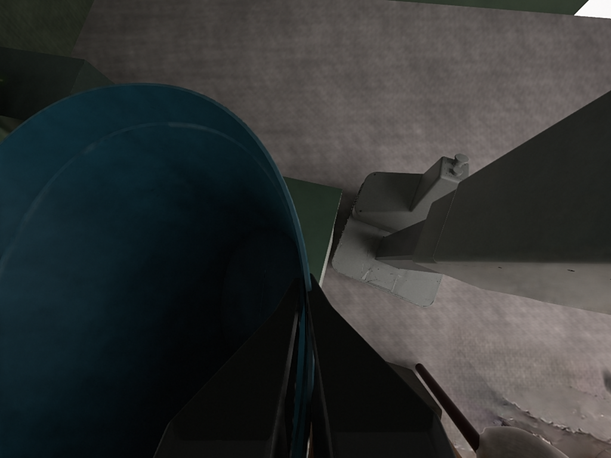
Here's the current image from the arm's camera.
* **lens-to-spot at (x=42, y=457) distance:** 14.9cm
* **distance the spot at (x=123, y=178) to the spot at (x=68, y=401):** 18.3cm
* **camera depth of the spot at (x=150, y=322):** 24.2cm
